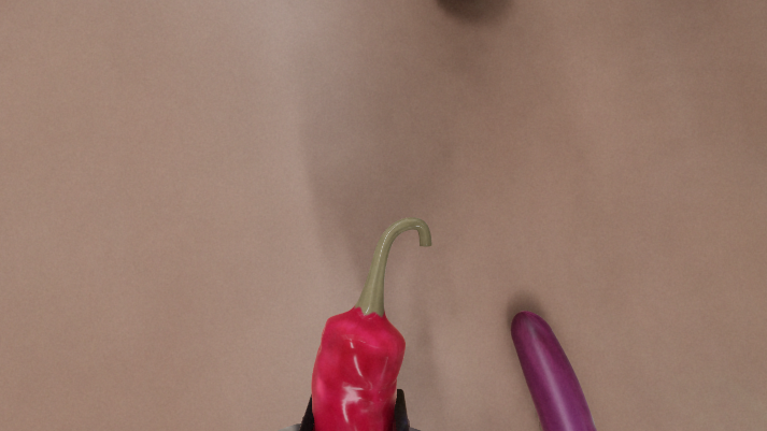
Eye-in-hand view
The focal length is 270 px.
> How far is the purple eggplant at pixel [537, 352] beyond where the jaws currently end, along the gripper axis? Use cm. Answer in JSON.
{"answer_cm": 6.3}
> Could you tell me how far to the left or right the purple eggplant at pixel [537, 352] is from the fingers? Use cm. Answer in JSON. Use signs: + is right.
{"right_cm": 13.8}
